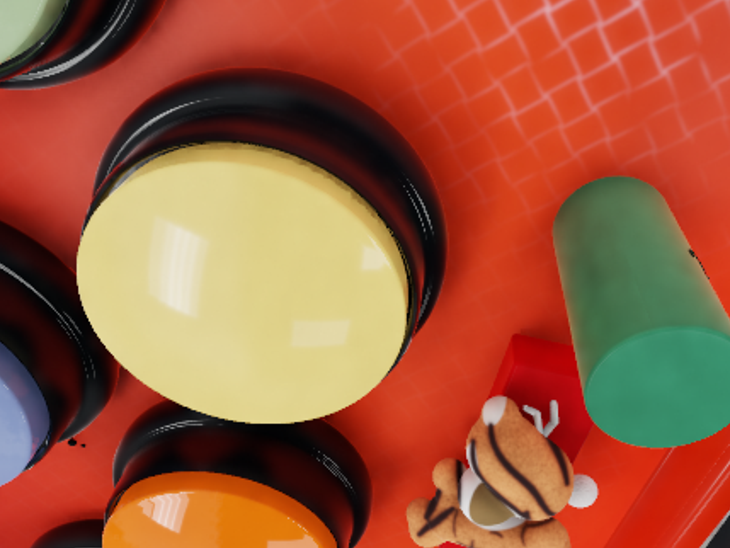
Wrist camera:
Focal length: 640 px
From the spot at (691, 431) to the green cylinder block at pixel (657, 356) it is 2.0 centimetres.
In this image, the depth of the orange tiger plush toy at pixel (502, 511) is roughly 17.2 centimetres.
The green cylinder block at pixel (657, 356) has a depth from the camera of 10.2 centimetres.
Straight-line distance, the yellow button at pixel (213, 230) to the orange tiger plush toy at pixel (502, 511): 10.9 centimetres.
